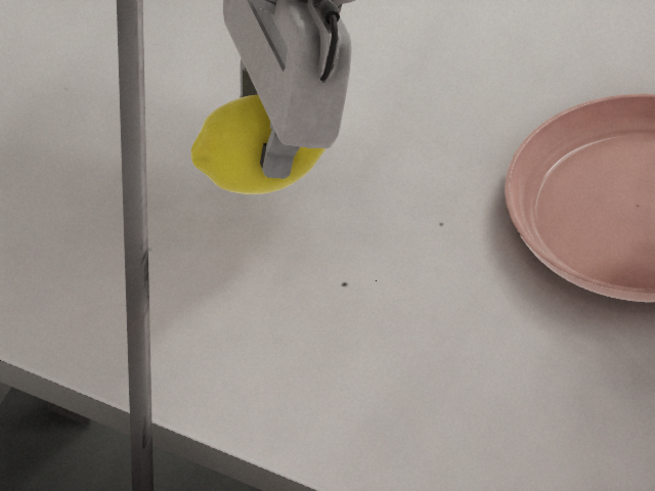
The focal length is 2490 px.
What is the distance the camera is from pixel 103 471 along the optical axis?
8.198 ft

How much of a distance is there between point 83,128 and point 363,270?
0.237m

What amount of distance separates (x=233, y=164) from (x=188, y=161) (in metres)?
0.139

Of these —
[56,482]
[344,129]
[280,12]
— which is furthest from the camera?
[56,482]

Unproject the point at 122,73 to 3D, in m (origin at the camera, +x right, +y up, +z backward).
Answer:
(-0.109, 0.092, -1.322)

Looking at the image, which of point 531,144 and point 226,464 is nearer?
point 226,464

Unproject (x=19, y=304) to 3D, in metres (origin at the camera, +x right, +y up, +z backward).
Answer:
(-0.204, -0.039, -1.652)

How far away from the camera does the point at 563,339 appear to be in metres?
1.646

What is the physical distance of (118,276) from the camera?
1671mm

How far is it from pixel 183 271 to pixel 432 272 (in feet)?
0.551

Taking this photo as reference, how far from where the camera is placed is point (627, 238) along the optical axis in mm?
1696

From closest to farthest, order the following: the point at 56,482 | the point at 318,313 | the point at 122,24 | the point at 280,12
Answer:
the point at 122,24 < the point at 280,12 < the point at 318,313 < the point at 56,482

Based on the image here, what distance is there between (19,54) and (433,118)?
1.003ft

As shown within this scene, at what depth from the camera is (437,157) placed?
1758 mm

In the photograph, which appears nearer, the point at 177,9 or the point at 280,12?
the point at 280,12

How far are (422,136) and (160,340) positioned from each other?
264 mm

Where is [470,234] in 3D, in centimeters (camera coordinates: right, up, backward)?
(9.8, 0.7, -170.8)

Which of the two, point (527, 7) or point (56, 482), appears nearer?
point (527, 7)

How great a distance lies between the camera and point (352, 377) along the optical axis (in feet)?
5.309

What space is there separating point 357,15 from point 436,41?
6.4cm

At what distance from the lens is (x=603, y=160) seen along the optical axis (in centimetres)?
175.2

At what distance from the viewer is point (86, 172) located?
5.697 ft

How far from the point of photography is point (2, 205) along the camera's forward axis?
171.3cm
